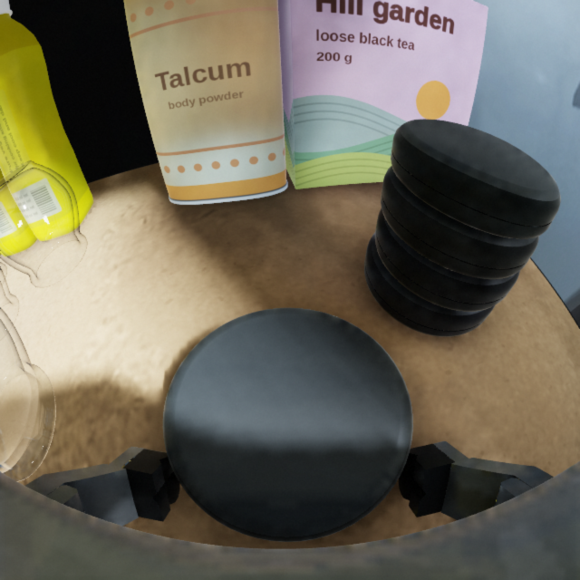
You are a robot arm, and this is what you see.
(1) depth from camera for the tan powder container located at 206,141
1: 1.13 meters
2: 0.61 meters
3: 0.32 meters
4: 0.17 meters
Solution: 4: 0.17 meters
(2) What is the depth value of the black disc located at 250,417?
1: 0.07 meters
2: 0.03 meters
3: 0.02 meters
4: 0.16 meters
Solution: 1: 0.07 meters
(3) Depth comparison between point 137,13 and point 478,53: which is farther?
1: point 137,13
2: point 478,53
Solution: 2: point 478,53
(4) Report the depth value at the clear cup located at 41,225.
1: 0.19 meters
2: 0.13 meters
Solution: 2: 0.13 meters
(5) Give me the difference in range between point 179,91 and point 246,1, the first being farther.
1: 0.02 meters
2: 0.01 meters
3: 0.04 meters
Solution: 3: 0.04 meters
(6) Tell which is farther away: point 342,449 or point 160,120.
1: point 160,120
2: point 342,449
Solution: 1: point 160,120
